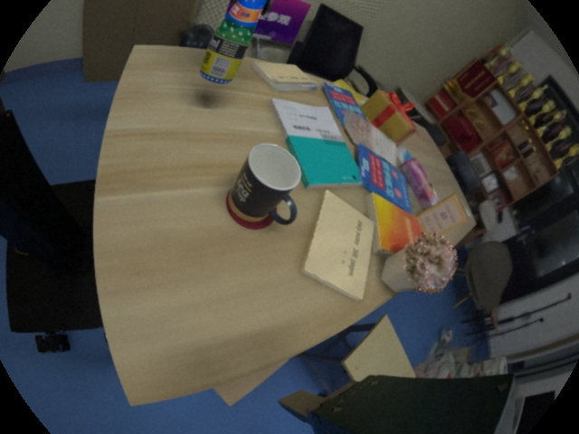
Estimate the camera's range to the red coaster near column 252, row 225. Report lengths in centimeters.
35.0
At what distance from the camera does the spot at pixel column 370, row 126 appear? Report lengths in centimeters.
71.0
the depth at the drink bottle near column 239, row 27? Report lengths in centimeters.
26.2
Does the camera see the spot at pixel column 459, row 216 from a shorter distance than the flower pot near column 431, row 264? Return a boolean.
False
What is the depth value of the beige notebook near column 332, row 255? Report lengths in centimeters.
38.8
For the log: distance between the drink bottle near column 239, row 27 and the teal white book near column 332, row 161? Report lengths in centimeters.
35.2
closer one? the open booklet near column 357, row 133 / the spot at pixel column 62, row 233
spot at pixel column 62, row 233
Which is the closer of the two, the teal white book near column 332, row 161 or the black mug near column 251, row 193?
black mug
